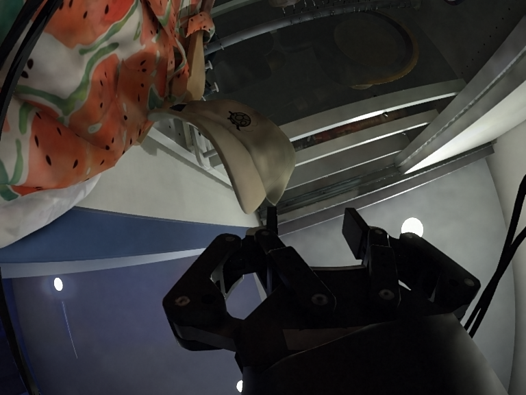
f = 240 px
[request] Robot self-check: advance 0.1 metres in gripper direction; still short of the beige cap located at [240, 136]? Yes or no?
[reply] No.
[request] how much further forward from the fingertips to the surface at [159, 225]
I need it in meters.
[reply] About 0.118 metres.
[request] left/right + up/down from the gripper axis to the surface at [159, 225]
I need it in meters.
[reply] Left 0.187 metres / down 0.073 metres.
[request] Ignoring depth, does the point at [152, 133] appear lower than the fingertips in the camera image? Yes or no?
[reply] No.
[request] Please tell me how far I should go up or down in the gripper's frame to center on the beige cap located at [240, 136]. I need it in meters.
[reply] Up 0.052 metres.
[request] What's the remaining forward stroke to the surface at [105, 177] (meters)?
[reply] About 0.059 metres.
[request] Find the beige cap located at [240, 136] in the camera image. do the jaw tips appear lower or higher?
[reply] Lower.
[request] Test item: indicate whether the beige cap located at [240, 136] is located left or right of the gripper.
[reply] Left.
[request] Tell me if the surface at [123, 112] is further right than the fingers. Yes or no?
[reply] No.
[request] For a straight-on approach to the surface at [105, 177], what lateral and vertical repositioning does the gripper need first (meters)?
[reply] Left 0.218 metres / up 0.017 metres.
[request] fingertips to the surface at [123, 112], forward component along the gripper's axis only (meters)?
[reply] About 0.018 metres.
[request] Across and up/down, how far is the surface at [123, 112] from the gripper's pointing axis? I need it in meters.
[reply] Left 0.153 metres / up 0.084 metres.
